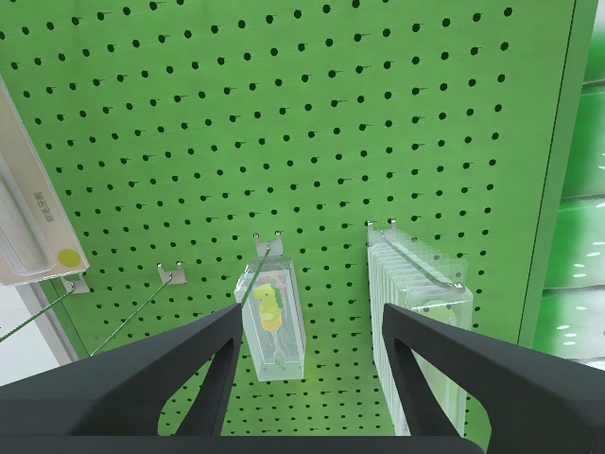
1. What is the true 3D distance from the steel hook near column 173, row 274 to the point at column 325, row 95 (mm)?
approximately 266 mm
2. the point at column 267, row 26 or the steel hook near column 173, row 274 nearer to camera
the point at column 267, row 26
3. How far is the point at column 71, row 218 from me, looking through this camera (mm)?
approximately 316 mm
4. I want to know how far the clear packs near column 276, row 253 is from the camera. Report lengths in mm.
approximately 311 mm
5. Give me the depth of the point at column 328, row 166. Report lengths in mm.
approximately 282 mm
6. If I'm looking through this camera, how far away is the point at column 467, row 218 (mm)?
approximately 293 mm
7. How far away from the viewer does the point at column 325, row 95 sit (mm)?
approximately 259 mm
